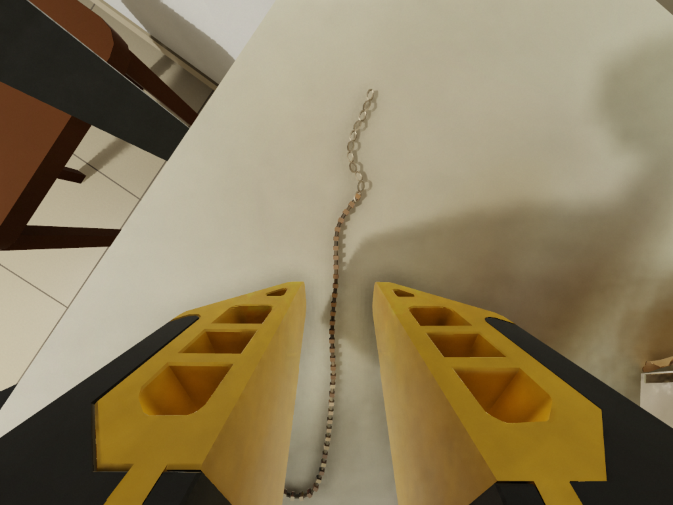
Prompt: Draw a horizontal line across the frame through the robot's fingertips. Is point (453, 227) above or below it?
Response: In the frame, point (453, 227) is above the robot's fingertips.

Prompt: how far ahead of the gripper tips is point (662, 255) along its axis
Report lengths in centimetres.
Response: Point (662, 255) is 2.4 centimetres ahead.

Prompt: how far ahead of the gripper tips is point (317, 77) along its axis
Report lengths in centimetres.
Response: Point (317, 77) is 5.7 centimetres ahead.

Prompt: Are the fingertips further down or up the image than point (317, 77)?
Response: In the image, the fingertips appear further down.

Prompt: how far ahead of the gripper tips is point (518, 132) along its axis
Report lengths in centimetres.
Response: Point (518, 132) is 4.8 centimetres ahead.

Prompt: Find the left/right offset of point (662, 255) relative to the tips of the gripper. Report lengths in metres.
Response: My estimate is 0.143 metres to the right.

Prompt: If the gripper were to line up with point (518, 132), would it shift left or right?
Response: Pretty sure it's right.

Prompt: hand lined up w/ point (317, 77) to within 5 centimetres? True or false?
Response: false

